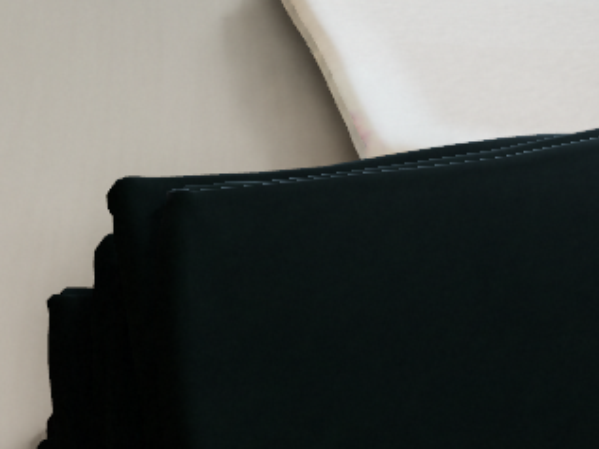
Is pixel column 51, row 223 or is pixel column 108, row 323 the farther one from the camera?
Pixel column 51, row 223 sits farther back.
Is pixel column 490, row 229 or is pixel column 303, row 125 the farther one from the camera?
Pixel column 303, row 125 sits farther back.
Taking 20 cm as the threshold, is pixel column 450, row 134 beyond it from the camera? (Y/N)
Y
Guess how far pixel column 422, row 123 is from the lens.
Around 45.8 cm.
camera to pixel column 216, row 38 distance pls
Pixel column 216, row 38 sits about 49.9 cm away.
